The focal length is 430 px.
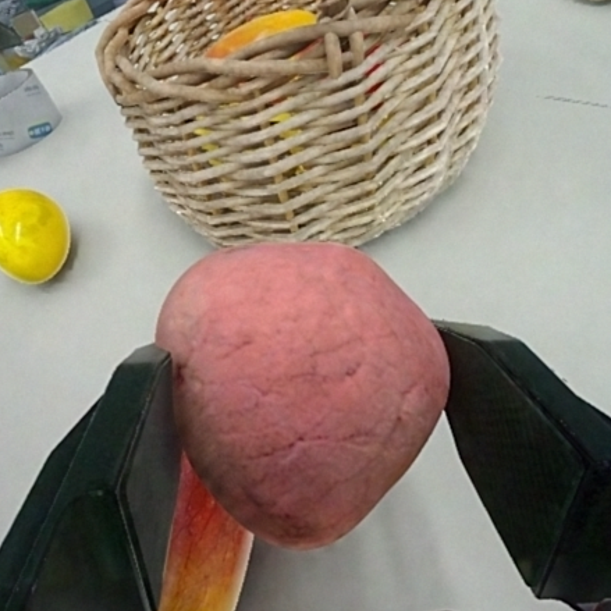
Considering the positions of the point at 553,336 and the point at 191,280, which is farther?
the point at 553,336

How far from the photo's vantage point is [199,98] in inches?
6.14

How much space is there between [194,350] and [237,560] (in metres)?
0.09

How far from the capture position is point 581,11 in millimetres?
324

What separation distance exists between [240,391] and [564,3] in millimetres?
422

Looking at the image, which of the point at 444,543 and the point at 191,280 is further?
the point at 444,543

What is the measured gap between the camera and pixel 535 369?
0.227 ft

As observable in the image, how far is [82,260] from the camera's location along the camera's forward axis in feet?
0.88

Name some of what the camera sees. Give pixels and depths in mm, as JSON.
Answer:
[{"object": "tape roll", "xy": [7, 114], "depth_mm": 370}, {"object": "pink peach", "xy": [281, 390], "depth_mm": 62}, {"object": "yellow fruit", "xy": [16, 242], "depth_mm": 224}, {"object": "wicker basket", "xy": [240, 212], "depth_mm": 201}]

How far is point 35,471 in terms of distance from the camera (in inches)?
7.23

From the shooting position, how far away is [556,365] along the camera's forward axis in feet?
0.56

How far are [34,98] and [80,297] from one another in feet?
0.90

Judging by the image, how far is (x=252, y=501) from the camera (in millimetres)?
67

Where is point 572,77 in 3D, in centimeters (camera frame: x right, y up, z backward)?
(16.5, 14.4, -27.8)

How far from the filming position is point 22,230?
0.740 ft

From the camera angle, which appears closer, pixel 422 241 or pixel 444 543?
pixel 444 543

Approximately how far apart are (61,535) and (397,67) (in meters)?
0.18

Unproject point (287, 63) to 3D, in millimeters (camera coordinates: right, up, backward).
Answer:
(-7, 86, -145)
